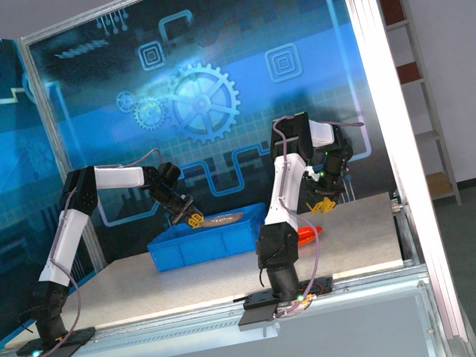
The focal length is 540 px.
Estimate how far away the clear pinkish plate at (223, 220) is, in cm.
170.6
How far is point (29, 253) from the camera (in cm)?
181.4
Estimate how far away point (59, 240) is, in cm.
138.7
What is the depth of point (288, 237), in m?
1.161
